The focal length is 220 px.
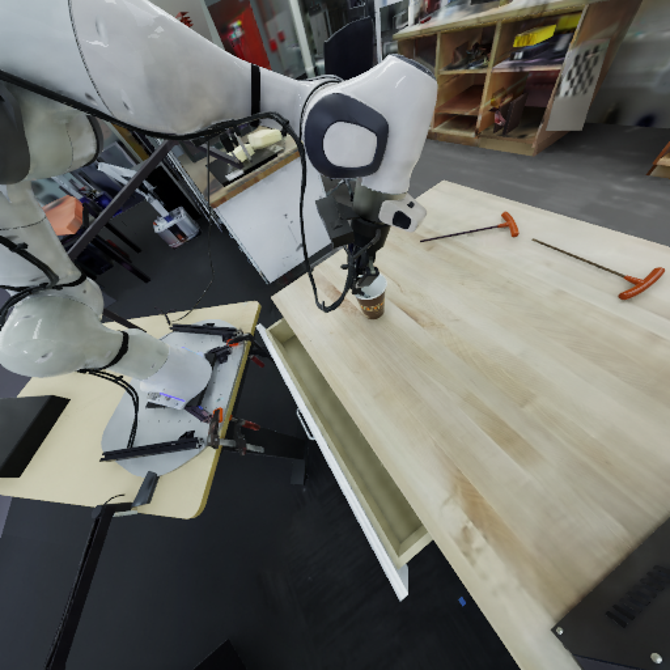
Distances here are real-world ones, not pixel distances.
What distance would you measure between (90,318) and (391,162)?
0.613 meters

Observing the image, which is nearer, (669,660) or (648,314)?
(669,660)

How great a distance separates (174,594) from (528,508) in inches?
68.44

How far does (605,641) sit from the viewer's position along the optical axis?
23.8cm

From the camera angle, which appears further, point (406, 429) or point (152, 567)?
point (152, 567)

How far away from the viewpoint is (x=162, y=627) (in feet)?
3.593

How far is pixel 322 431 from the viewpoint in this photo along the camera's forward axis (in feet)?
1.869

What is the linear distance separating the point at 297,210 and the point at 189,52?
1.689 metres

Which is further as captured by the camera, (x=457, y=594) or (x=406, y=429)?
(x=457, y=594)

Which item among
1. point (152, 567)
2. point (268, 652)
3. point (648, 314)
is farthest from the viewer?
point (152, 567)

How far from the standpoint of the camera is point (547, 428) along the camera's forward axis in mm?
405

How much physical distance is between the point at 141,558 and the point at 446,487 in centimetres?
186.5

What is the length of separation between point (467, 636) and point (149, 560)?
1605 mm

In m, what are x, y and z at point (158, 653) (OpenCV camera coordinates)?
(-0.826, 1.495, 1.050)

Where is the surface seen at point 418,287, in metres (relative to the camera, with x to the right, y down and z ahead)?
(0.240, -0.138, 0.645)

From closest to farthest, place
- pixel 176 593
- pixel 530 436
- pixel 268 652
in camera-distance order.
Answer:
pixel 530 436
pixel 268 652
pixel 176 593

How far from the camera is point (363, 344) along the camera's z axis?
1.960 feet

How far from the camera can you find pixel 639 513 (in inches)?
12.88

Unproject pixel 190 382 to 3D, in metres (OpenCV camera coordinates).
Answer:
(-0.419, 0.138, 0.649)

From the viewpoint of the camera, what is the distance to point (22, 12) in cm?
19.3

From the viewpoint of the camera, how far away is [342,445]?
0.632 meters

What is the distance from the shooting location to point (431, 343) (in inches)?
21.55

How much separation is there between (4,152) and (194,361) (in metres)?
0.526
